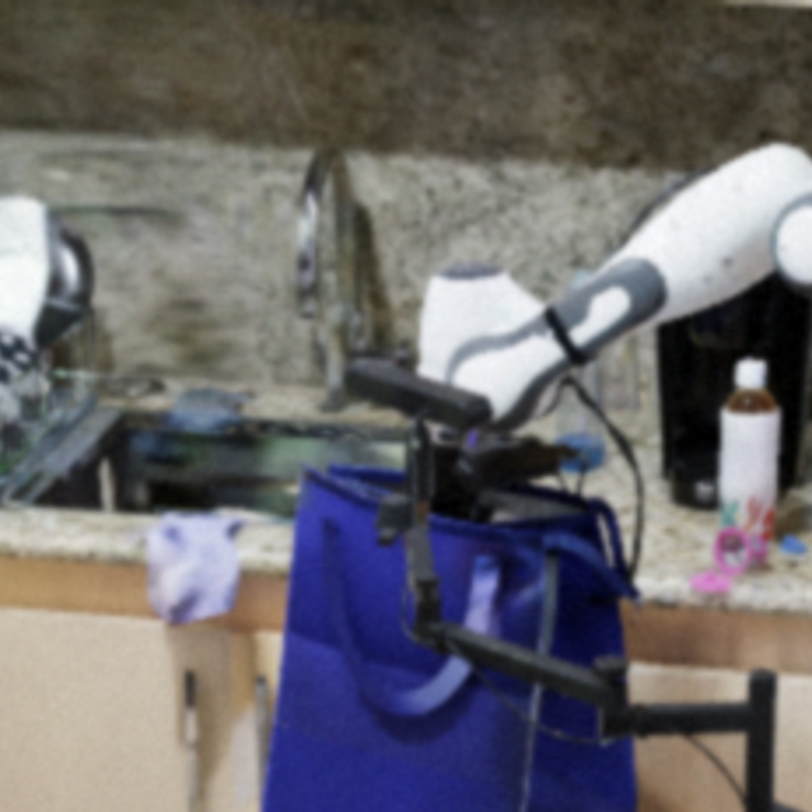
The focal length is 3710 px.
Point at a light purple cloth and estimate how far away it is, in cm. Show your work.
Position in the image: (201, 593)
Edge pixels: (147, 566), (237, 572)
Span in the image = √((237 − 147)² + (572 − 566)²) = 90 px
Actual span ≈ 10.0 cm
Depth = focal length × actual span / span in the image = 3710 × 10.0 / 90 = 412.2 cm
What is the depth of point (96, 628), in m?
4.251
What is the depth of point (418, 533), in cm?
348.1
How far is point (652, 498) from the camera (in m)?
4.321
